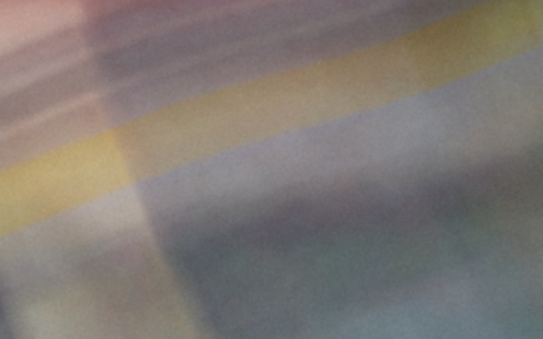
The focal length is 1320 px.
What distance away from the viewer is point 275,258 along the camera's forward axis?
0.488 ft

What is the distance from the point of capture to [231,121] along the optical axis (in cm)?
14.9

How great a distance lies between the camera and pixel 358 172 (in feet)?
0.49

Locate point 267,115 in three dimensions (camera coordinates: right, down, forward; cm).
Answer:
(0.0, -0.6, 15.0)

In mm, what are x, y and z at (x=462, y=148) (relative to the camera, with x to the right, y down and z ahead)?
(22, -2, 150)

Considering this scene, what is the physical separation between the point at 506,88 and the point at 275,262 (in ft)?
0.11

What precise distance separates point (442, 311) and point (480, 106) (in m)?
0.02

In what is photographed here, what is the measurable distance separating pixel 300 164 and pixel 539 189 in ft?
0.09

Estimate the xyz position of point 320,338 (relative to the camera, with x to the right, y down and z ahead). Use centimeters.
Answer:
(0.6, 1.9, 14.8)

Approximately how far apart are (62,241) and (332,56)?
0.04 m

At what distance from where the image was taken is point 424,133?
15.0 centimetres

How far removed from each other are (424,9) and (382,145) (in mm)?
16

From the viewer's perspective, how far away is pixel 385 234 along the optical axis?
0.15m

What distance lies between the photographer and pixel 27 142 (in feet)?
0.49

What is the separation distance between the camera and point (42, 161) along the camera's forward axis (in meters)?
0.15

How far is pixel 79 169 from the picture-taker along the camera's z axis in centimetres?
14.9

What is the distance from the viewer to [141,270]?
0.15 metres
